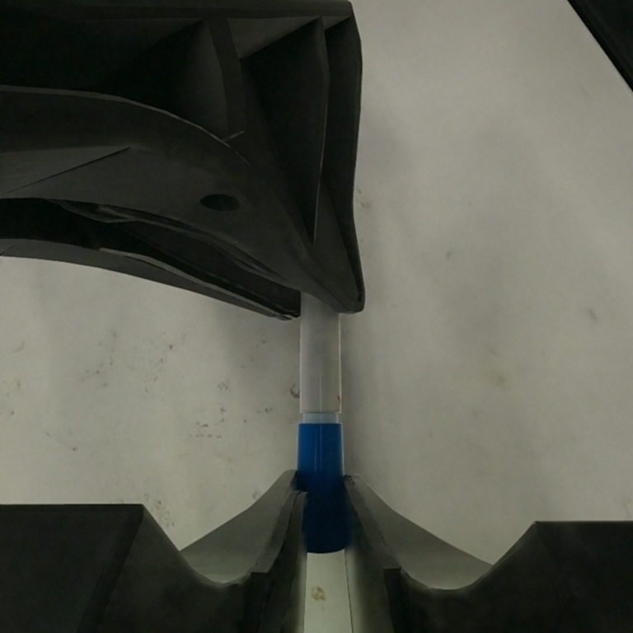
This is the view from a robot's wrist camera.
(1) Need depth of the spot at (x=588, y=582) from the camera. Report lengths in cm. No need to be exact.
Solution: Estimated at 2 cm.
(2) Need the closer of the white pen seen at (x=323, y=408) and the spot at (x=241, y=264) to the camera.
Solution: That would be the spot at (x=241, y=264).
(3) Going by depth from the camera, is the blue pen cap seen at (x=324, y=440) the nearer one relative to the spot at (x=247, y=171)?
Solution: No.
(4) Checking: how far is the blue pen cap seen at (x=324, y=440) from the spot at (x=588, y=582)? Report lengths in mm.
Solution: Close to 107 mm.
